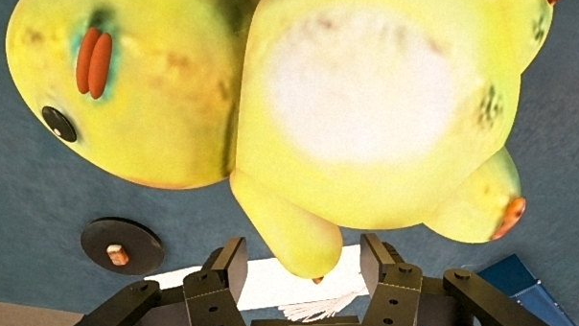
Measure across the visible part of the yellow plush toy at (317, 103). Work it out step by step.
Real size ~ 17.2 cm
Edge pixels: (6, 52), (508, 135)
Size in pixels = sqrt((508 - 6)**2 + (135 - 52)**2) = 509 px
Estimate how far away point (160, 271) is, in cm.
28.5
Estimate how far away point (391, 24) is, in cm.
9.4
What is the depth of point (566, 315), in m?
0.29
